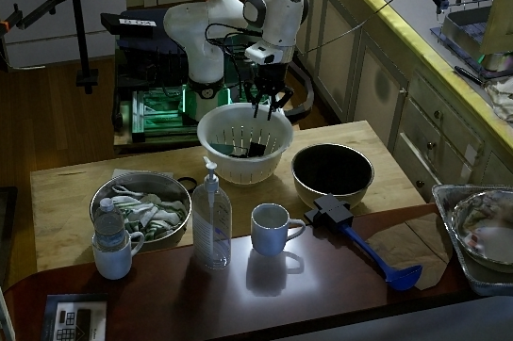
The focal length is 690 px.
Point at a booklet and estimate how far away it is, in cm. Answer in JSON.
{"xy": [76, 329], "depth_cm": 141.0}
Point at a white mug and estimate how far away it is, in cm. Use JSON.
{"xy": [123, 261], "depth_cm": 146.9}
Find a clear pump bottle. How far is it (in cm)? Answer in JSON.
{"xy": [206, 233], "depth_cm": 145.5}
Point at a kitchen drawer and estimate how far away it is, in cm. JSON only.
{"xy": [441, 159], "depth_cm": 252.1}
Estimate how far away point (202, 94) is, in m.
2.176
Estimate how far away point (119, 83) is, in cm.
241.6
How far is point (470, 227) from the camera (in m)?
1.582
